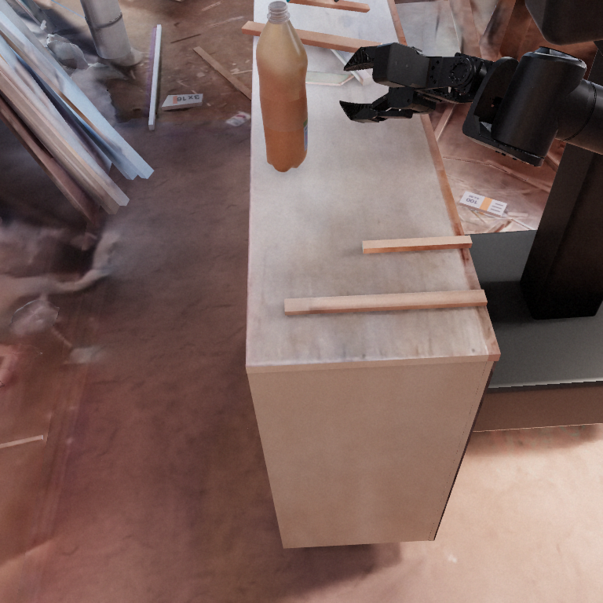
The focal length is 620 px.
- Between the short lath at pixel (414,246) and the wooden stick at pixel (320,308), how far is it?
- Around 212 mm.
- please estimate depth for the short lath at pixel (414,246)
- Around 1069 mm.
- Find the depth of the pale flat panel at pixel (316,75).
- Around 1441 mm.
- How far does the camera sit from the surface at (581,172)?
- Around 1371 mm.
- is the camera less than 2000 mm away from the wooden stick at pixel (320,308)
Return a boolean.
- True
